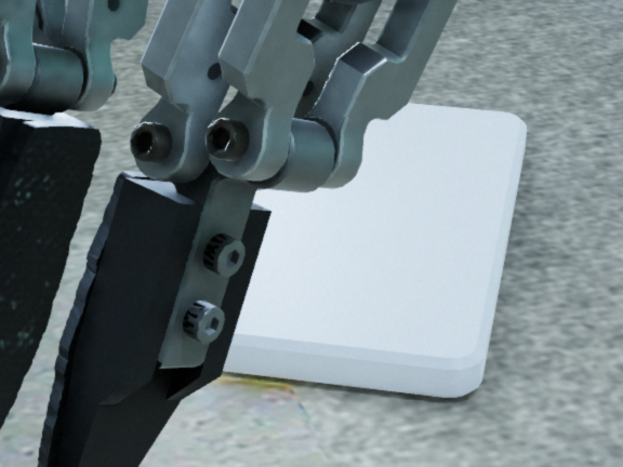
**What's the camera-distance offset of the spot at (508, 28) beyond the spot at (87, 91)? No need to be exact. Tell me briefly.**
By about 36 cm.

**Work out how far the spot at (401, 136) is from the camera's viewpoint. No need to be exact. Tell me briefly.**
The spot at (401, 136) sits about 50 cm away.

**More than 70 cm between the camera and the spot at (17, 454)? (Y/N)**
N

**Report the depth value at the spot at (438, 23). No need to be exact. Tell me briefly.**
The depth is 24 cm.

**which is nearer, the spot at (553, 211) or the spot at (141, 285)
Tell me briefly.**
Looks like the spot at (141, 285).

